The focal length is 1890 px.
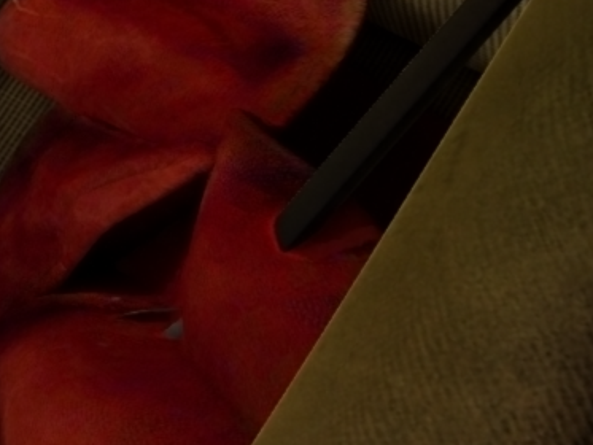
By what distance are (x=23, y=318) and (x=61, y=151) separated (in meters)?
0.126

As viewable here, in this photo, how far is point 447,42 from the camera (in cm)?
107.2

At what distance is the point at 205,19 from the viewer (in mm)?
1261

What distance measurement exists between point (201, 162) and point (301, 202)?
7.1cm

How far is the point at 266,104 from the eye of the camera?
118.1cm

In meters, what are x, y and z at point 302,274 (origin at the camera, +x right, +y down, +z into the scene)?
(0.004, 0.031, 1.136)

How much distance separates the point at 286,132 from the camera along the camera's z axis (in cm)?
133.0

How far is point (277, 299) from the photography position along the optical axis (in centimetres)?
113.1

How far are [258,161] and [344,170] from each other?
6.1 centimetres

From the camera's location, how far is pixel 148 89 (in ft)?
4.010

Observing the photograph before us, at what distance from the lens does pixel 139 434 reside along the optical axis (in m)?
1.123

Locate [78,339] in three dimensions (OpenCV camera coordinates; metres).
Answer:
(-0.136, 0.073, 1.181)

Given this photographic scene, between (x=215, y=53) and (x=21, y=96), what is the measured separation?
226mm

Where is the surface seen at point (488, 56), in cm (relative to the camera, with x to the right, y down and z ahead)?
(13.2, -11.4, 130.0)

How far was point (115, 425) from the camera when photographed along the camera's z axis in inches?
44.37

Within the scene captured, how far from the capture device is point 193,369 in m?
1.148

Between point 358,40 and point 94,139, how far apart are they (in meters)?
0.215
